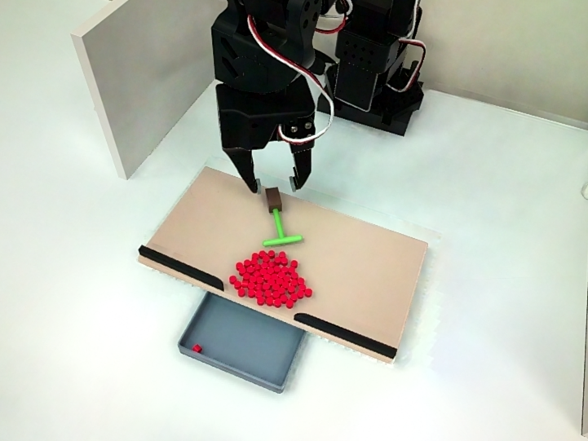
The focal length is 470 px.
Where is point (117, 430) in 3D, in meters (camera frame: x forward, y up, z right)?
(0.314, -0.141, -0.119)

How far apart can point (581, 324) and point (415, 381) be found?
0.152 meters

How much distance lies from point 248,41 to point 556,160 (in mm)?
373

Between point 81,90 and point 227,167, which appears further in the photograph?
point 81,90

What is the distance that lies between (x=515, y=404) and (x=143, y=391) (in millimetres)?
266

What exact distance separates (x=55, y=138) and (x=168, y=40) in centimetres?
15.7

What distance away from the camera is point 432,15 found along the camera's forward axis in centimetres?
52.9

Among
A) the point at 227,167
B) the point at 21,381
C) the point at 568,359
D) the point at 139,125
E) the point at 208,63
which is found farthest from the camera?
the point at 208,63

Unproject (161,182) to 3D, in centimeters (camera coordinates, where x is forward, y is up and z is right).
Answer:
(45.0, 3.7, -12.7)

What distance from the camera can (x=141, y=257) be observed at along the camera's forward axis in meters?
0.377

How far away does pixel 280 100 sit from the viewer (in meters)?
0.318

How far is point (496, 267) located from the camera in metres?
0.412

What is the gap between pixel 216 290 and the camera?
14.29 inches

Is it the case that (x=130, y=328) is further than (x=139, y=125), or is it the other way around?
(x=139, y=125)

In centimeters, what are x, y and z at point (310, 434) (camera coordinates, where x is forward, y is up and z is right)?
(31.9, -14.6, 1.1)

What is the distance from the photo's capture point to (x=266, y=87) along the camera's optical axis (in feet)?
0.981

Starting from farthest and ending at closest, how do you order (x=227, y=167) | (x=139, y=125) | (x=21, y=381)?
(x=227, y=167) > (x=139, y=125) > (x=21, y=381)

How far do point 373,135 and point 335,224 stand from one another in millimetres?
144

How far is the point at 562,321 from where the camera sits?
0.384 m

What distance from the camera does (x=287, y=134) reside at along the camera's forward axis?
32.6 cm

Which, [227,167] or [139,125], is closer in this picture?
[139,125]

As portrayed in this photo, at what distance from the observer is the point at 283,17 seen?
26.4 centimetres

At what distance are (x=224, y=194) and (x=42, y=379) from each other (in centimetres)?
20.1
